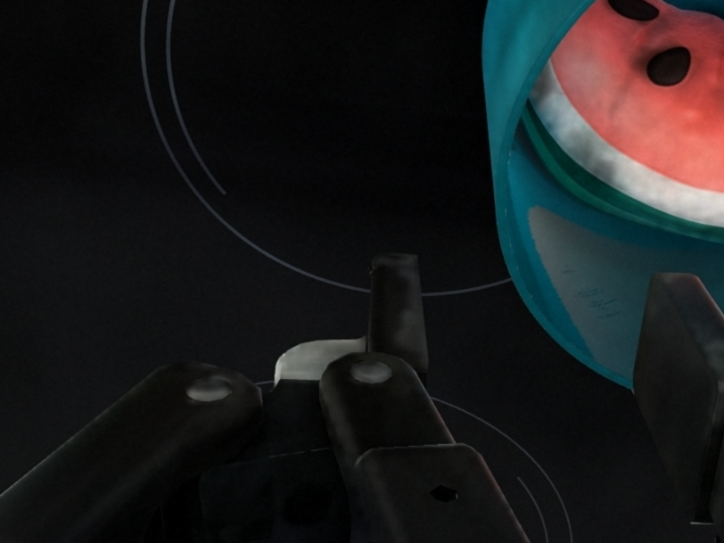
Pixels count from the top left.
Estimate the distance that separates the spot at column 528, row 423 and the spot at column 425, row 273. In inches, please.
Somewhere around 2.7 inches.
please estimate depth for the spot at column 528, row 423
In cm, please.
I'd say 34.1 centimeters.
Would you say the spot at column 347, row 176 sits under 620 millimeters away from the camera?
yep
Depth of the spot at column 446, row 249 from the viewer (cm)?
I'd say 30.3 centimeters.
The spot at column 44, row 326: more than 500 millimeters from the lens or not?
nope
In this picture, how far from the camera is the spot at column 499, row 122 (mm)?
It's about 200 millimeters away.
